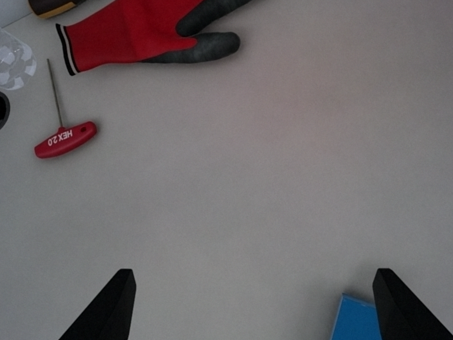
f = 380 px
Relative to where the hand is now, is pixel <75, 230> left or right? left
In which direction and by how much should the end effector translate sideways to align with pixel <226, 26>? Answer in centimetres. Just the number. Positive means right. -2.1
Distance the end effector must still advance to draw even with pixel <75, 230>? Answer in centimetres. Just the number. 21.8
